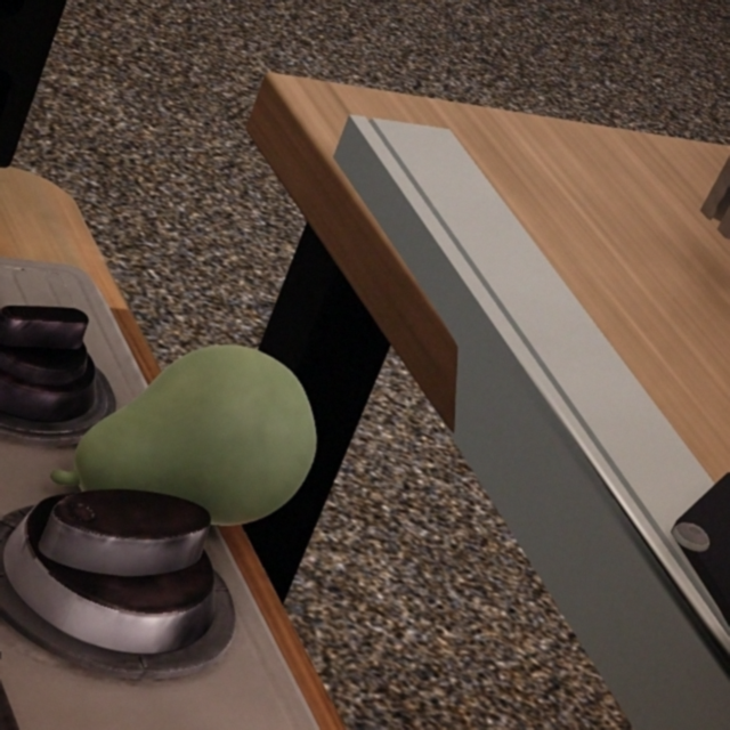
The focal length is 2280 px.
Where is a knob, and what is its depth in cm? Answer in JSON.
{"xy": [59, 554], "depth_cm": 48.4}
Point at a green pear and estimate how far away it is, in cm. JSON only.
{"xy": [187, 436], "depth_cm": 51.5}
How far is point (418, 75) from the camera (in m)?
2.401
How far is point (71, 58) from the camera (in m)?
2.124
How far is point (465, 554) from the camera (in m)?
1.625
